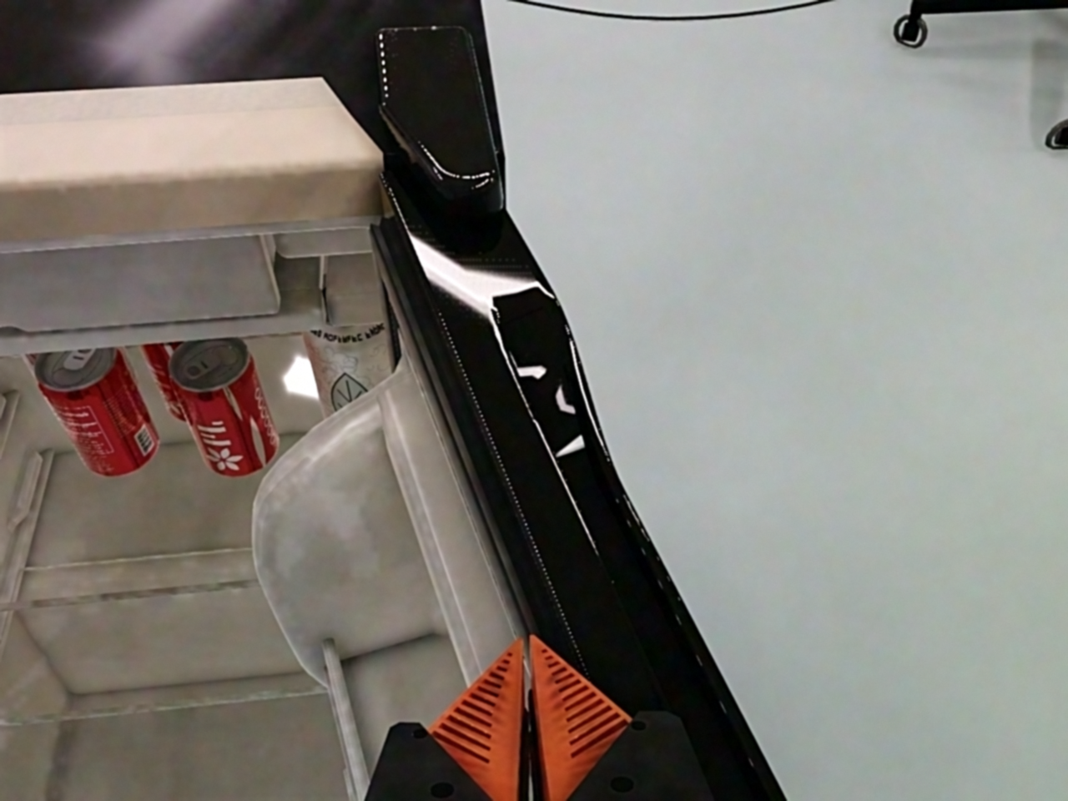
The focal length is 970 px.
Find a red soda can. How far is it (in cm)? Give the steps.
Pixel: (209, 399)
Edge pixels: (186, 418), (264, 392)
Span in pixels = sqrt((264 - 186)^2 + (418 - 392)^2) = 82 px
Real span: about 5.4 cm
Depth = focal length * real span / span in pixels = 970 * 5.4 / 82 = 63.9 cm
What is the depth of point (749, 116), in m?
1.726
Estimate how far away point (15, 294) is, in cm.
42.9
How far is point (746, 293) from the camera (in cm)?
143.4
